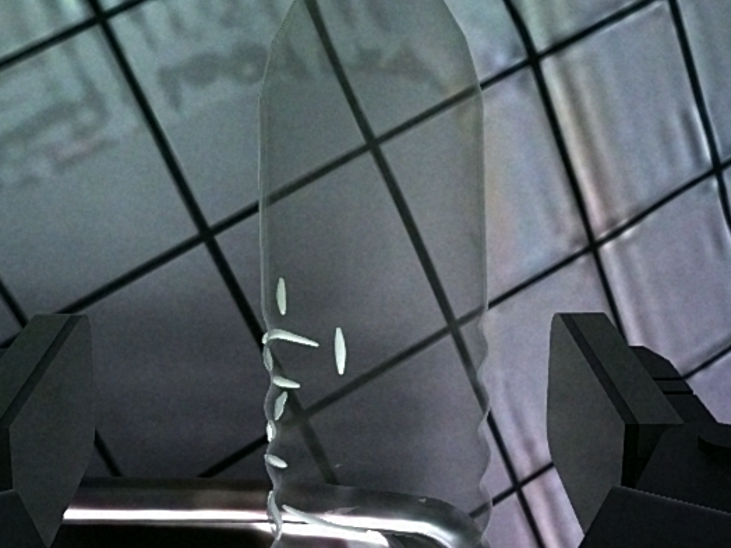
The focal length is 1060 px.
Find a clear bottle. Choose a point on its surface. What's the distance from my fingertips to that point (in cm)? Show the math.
Where the fingertips would meet: at (322, 377), depth: about 15.2 cm
Clear bottle: at (362, 180), depth: about 17.2 cm
Forward = object depth - fingertip depth = 17.2 - 15.2 = 2.0 cm
Right of the fingertips: about 0.6 cm
Down from the fingertips: about -2.8 cm
Straight-line distance = sqrt(forward^2 + right^2 + down^2) = sqrt(2.0^2 + 0.6^2 + (-2.8)^2) = 3.5 cm
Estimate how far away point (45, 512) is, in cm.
12.7
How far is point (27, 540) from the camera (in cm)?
8.2
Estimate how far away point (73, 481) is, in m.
0.141
